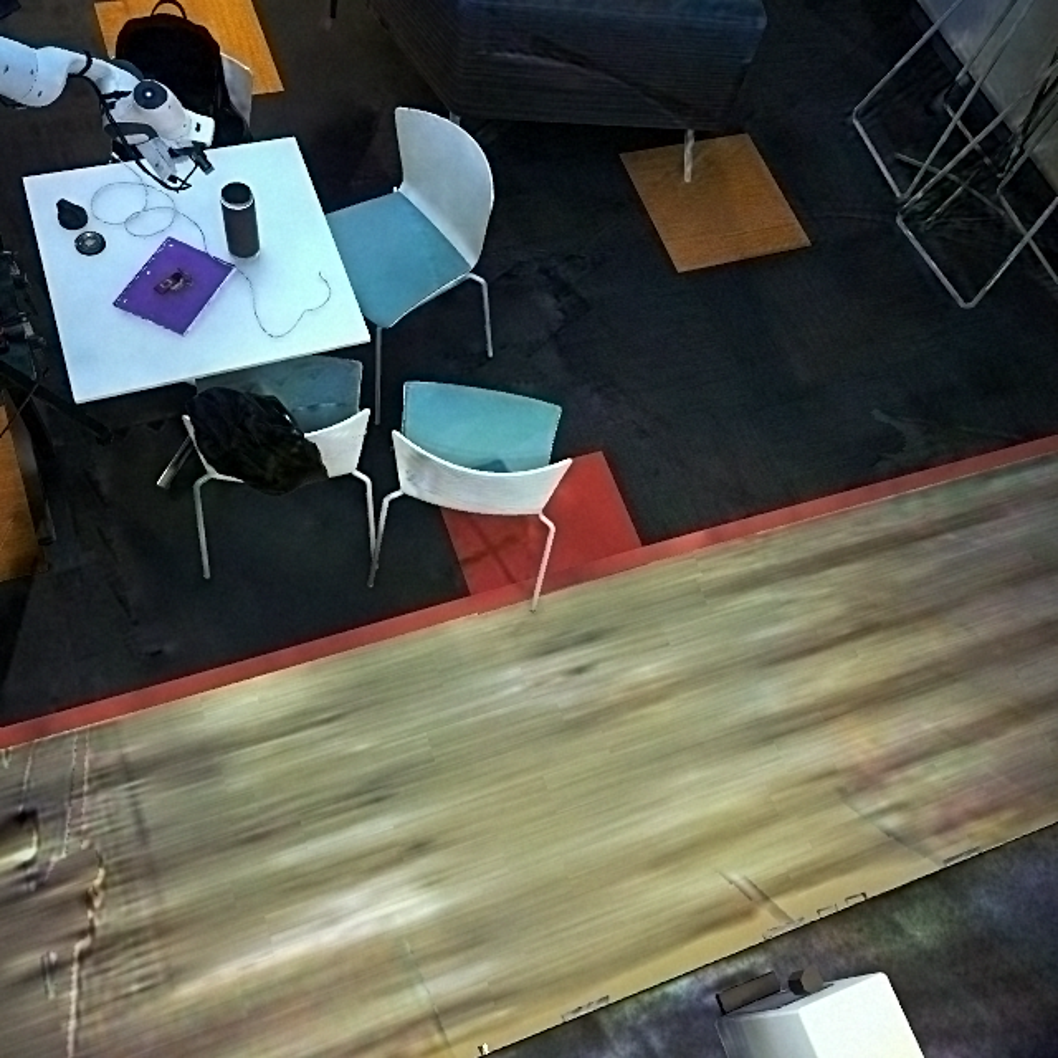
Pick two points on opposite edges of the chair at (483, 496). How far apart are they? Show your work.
Actual size ≈ 39.4 cm
Edge pixels: (400, 483), (543, 506)
Size in pixels = √((543 - 400)² + (506 - 483)²) = 145 px
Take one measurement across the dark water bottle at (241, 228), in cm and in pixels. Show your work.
Actual size ≈ 21.4 cm
Edge pixels: (234, 181), (246, 260)
Size in pixels = √((246 - 234)² + (260 - 181)²) = 80 px
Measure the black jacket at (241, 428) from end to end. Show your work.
Actual size ≈ 32.8 cm
Edge pixels: (209, 388), (292, 492)
Size in pixels = √((292 - 209)² + (492 - 388)²) = 133 px
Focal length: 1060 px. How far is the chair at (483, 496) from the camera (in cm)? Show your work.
Depth = focal length · actual size / size in pixels = 1060 · 39.4 / 145 = 288.0 cm
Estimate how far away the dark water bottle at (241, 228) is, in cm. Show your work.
Depth = focal length · actual size / size in pixels = 1060 · 21.4 / 80 = 283.6 cm
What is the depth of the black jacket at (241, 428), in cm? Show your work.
Depth = focal length · actual size / size in pixels = 1060 · 32.8 / 133 = 261.4 cm
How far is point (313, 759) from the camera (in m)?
3.028
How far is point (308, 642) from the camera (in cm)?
318.3
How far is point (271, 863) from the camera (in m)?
2.883
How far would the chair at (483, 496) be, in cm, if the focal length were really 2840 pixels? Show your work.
Depth = focal length · actual size / size in pixels = 2840 · 39.4 / 145 = 771.7 cm
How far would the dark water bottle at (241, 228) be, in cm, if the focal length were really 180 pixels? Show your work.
Depth = focal length · actual size / size in pixels = 180 · 21.4 / 80 = 48.1 cm
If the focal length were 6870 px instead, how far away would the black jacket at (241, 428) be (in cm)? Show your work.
Depth = focal length · actual size / size in pixels = 6870 · 32.8 / 133 = 1694.3 cm
